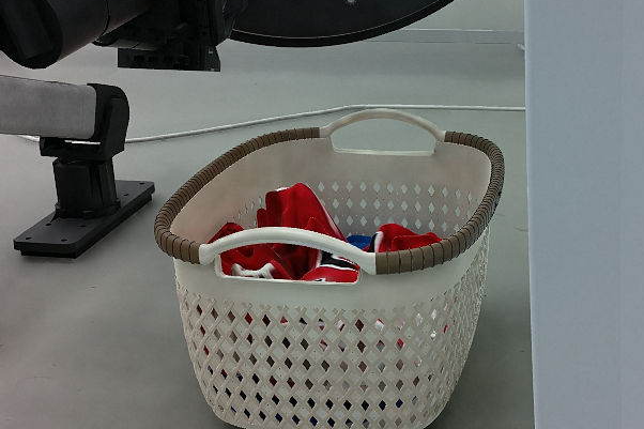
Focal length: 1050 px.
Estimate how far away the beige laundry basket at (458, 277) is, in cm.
75.0
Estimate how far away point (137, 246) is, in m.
1.096
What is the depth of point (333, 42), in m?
0.912
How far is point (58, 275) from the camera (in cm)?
102.9
